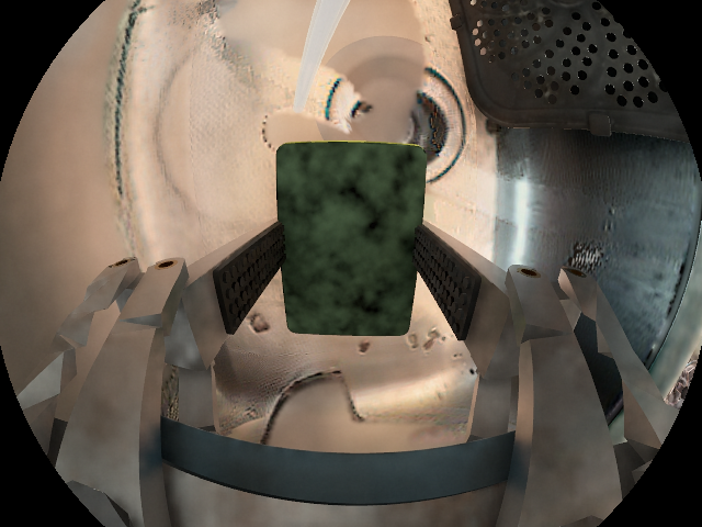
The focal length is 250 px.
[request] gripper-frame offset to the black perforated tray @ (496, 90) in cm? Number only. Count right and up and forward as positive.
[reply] [+9.2, +9.5, +1.3]
